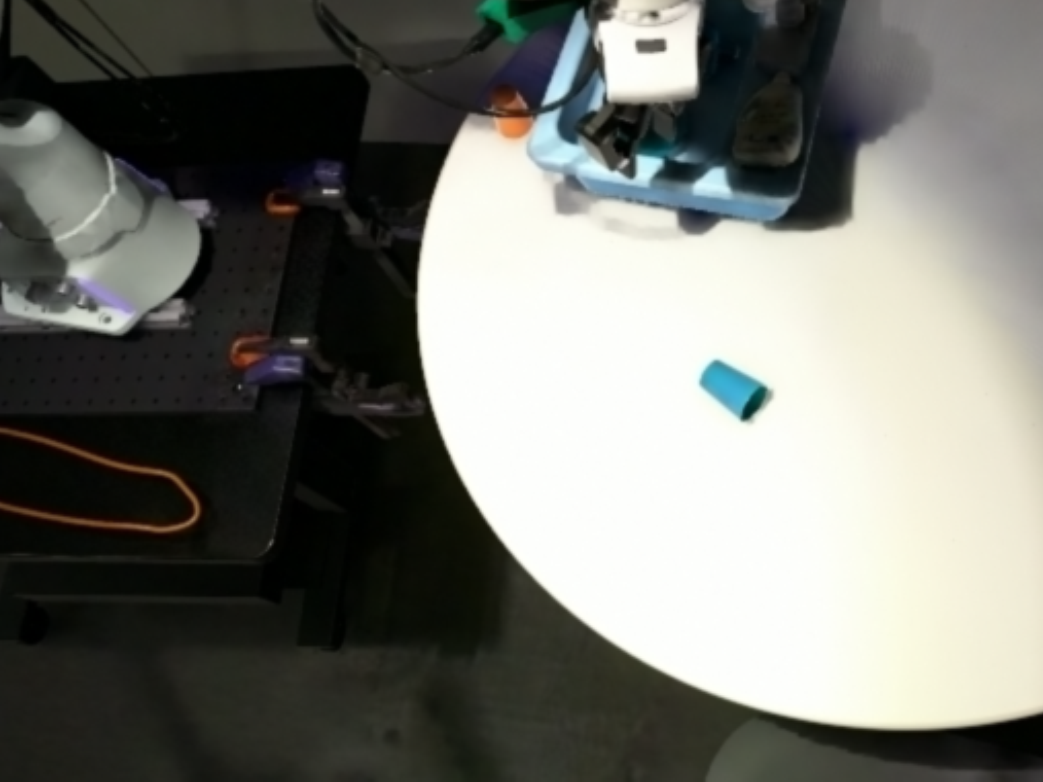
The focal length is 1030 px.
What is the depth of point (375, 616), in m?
1.977
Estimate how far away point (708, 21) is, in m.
1.056
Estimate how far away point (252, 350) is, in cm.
107.2
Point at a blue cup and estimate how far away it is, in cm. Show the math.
Position in the image: (733, 396)
Endpoints: (705, 370), (760, 407)
Span in the image = sqrt((760 - 705)^2 + (407 - 370)^2) = 66 px
Real span ≈ 6.3 cm
Distance from the camera = focal length * real span / span in the image = 1030 * 6.3 / 66 = 98.3 cm
